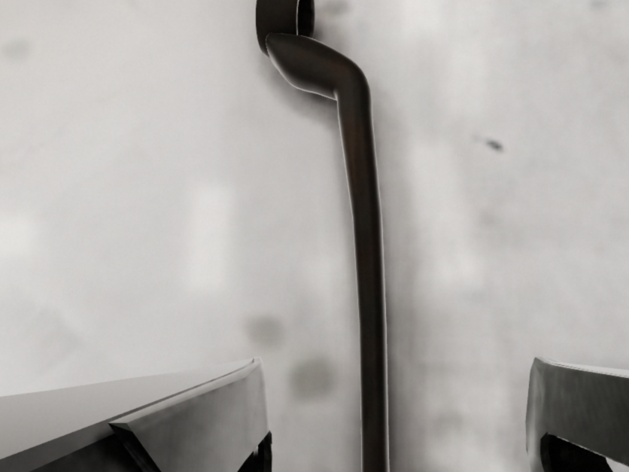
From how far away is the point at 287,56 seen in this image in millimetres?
143

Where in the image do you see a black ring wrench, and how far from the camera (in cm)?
[279,31], 14.5 cm

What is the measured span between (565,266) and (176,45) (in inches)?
4.63

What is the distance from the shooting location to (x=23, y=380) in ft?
0.450

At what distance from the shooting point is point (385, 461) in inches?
4.61

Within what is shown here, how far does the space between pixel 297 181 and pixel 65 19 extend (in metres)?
0.083

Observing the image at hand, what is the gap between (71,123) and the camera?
0.157 m

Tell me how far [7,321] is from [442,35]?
135 mm

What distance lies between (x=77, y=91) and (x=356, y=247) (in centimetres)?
8.9

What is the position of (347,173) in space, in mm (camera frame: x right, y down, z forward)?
(8, -14, 135)

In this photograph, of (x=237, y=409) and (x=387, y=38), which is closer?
(x=237, y=409)

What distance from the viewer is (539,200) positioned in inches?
5.92

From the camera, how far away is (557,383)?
75mm

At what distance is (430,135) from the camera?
156 mm

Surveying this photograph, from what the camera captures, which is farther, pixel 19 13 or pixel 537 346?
pixel 19 13

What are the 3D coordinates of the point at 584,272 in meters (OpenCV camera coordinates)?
(0.066, 0.009, 0.145)

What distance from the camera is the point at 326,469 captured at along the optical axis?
131mm
